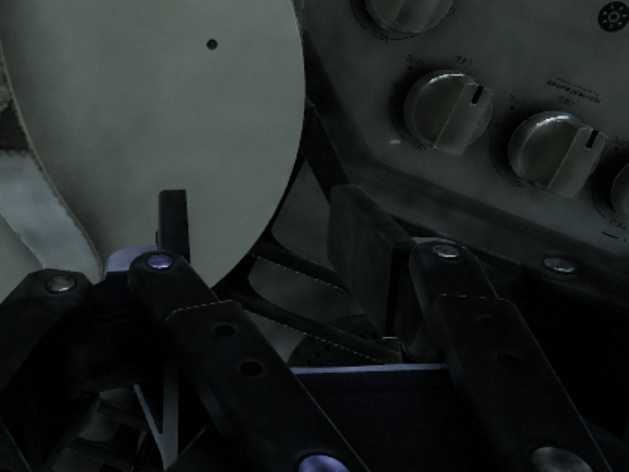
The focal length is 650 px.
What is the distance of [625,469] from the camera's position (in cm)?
9.7

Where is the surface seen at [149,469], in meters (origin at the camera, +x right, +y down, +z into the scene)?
(-0.112, 0.150, 0.443)

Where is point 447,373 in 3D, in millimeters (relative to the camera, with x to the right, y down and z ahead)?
(18, 19, 110)

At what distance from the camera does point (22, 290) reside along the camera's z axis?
0.11 m

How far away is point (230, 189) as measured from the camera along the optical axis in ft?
0.77

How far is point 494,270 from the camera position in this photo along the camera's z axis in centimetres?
14.5

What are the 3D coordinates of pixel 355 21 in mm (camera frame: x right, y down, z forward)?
(21, -119, 362)

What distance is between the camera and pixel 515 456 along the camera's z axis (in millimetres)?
84

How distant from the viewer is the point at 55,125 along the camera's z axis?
8.42 inches

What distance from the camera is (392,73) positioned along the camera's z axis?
0.38m

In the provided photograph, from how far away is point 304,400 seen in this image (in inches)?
3.40

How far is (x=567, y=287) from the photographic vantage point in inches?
5.17
